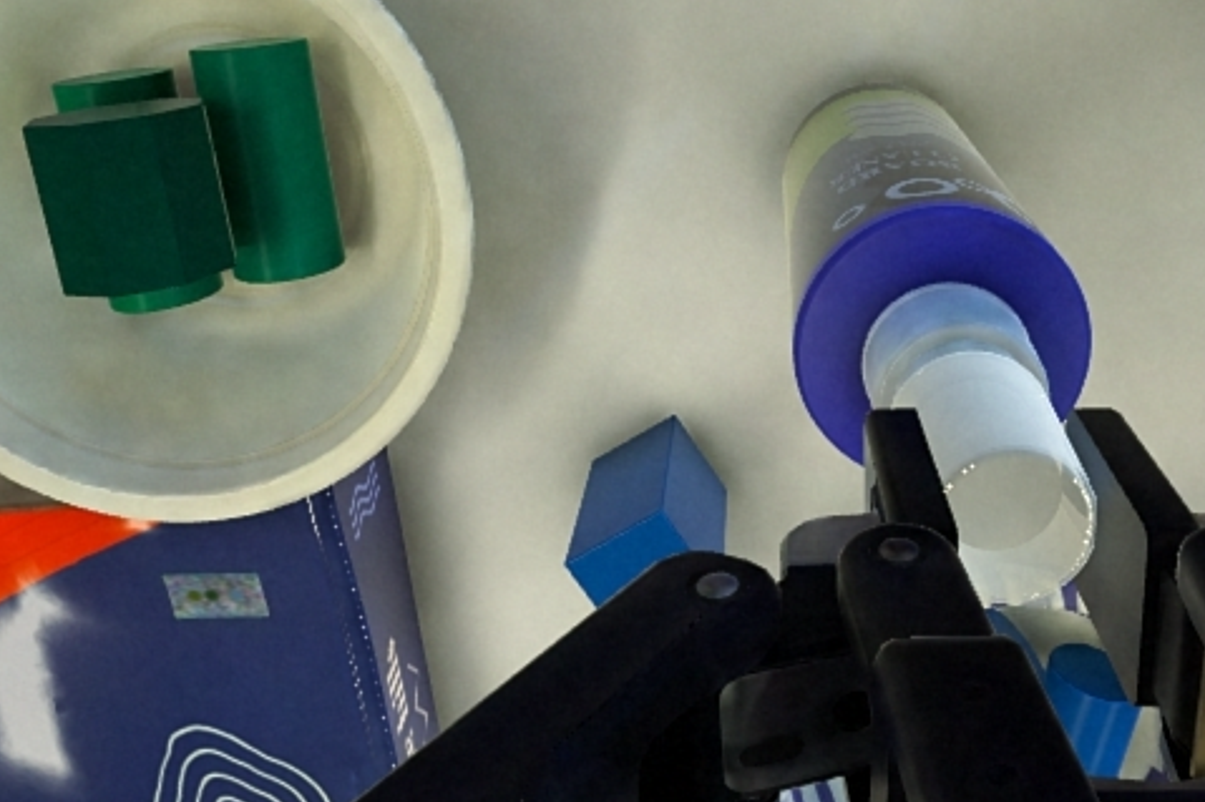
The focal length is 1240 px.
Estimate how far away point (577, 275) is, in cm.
35.2
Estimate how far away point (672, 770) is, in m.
0.121
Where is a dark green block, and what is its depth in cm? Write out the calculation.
Location: (144, 164)
Endpoints: (111, 105), (150, 291)
Size in pixels = sqrt((150 - 111)**2 + (291 - 105)**2) = 190 px
Real size ~ 4.6 cm
Distance = focal length * real size / size in pixels = 1240 * 4.6 / 190 = 30.0 cm
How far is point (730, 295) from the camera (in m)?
0.354
